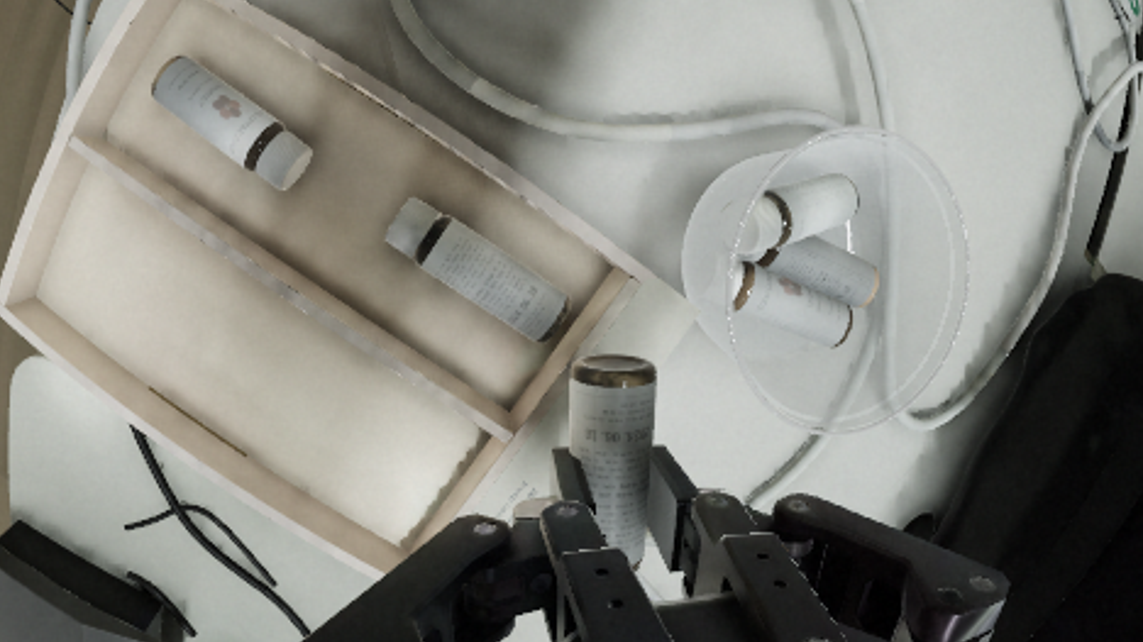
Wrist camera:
[INFO] the small bottle @ (423, 228) end-to-end length (millimeters): 78
[INFO] true width of the small bottle @ (423, 228) (millimeters): 23
[INFO] the clear round container @ (860, 389) z-depth (millimeters): 220
